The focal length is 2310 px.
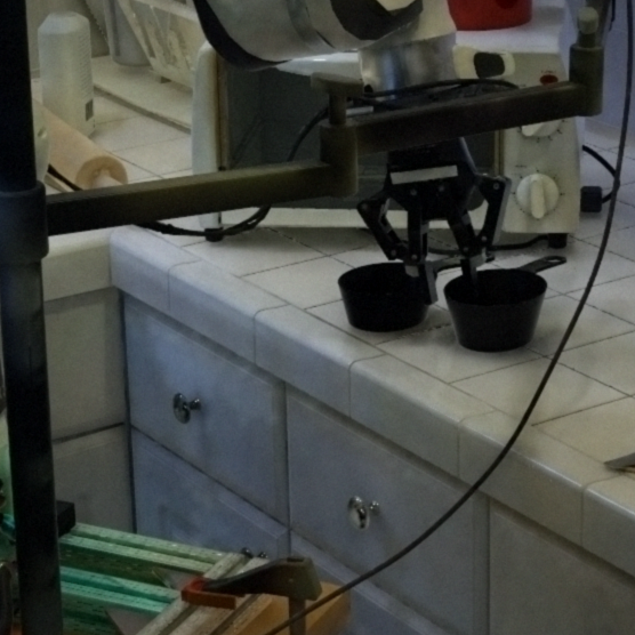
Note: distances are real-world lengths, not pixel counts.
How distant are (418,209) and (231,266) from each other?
11.35 inches

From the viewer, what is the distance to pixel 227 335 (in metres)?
2.153

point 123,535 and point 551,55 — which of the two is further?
point 551,55

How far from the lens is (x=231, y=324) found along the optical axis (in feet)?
7.033

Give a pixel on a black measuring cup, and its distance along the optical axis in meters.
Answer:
[507, 313], 1.972 meters

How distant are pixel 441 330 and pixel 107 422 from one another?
488 millimetres

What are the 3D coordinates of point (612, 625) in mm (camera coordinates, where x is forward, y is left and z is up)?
(1758, -225, -235)

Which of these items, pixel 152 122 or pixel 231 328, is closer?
pixel 231 328

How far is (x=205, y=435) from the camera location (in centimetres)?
225.8

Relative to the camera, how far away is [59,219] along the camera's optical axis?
1466mm

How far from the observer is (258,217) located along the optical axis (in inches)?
74.79

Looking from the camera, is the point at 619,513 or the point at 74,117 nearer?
the point at 619,513

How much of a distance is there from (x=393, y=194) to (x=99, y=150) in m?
0.501

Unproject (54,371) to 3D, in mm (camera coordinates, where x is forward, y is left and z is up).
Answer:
(2341, 267, -55)

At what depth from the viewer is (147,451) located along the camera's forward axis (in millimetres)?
2374

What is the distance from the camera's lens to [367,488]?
6.629 ft

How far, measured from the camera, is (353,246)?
89.52 inches

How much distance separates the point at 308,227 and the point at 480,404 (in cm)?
49.2

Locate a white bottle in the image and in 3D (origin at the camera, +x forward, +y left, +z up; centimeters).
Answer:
[70,42], at (259.6, 27.8, 30.9)
